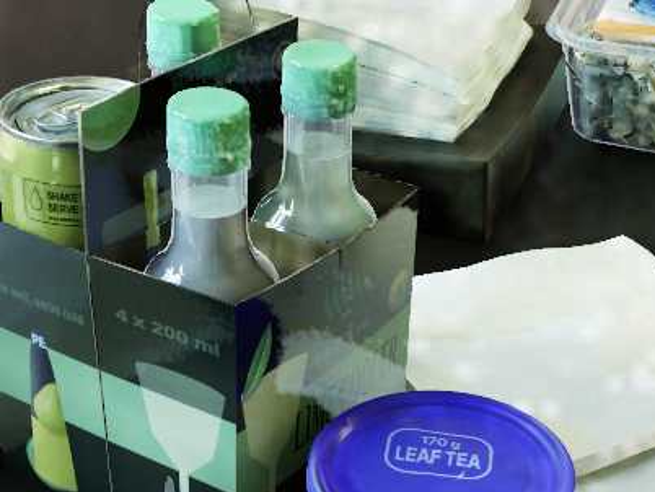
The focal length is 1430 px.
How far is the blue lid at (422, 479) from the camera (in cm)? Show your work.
Physical size ≈ 8.6 cm
Opposite edges: (306, 470), (575, 491)
Size in pixels = √((575 − 306)² + (491 − 470)²) = 270 px
Depth = focal length × physical size / size in pixels = 1430 × 8.6 / 270 = 45.5 cm
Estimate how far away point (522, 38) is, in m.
0.85
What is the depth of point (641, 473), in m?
0.57
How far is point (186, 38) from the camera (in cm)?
49.8
